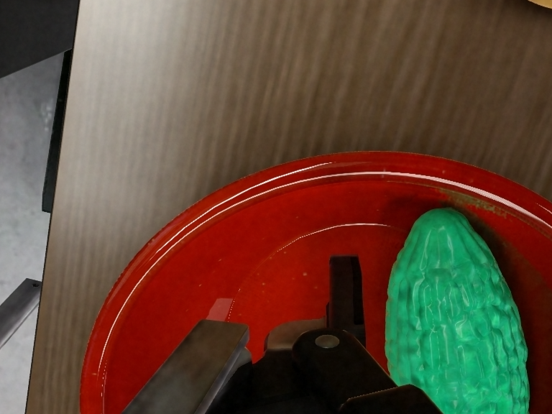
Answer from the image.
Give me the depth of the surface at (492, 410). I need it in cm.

19.9 centimeters.

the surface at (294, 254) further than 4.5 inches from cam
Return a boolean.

True

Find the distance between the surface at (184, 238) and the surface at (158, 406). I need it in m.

0.081 meters.

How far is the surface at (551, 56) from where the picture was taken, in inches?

8.3 inches.

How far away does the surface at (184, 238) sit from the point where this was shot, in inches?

7.0 inches.

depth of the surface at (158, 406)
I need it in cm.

9.9 centimeters.

